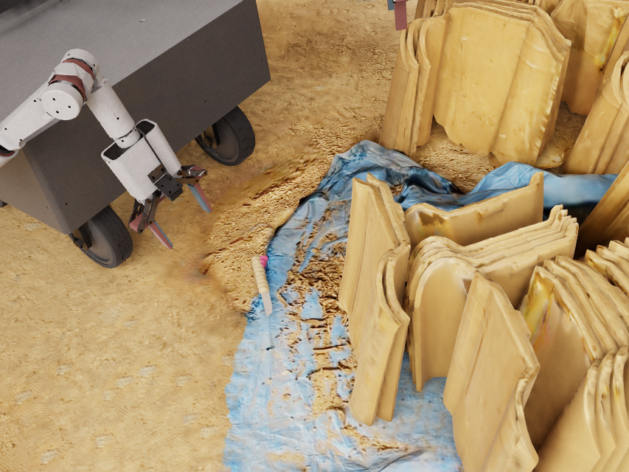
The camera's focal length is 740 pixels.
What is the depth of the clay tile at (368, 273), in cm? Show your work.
True span ≈ 37.3 cm
Edges: (366, 182), (373, 423)
Span in the image = √((373 − 366)² + (423 − 182)²) = 241 px
Depth = focal length × true span / span in the image = 740 × 37.3 / 241 = 114.5 cm
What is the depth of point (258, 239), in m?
1.510
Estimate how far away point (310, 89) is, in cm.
188.0
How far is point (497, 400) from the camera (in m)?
0.941
